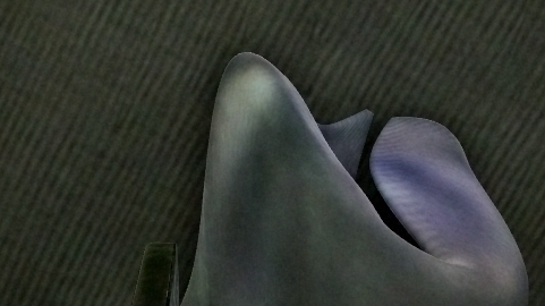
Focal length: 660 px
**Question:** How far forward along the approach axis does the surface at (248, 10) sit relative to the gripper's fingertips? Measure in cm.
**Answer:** ~3.8 centimeters

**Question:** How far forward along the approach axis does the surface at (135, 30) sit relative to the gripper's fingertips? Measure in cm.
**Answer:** ~3.7 centimeters

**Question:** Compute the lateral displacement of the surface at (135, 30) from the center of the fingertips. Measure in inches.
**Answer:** Left 2.3 inches

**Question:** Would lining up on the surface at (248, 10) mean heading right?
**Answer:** No

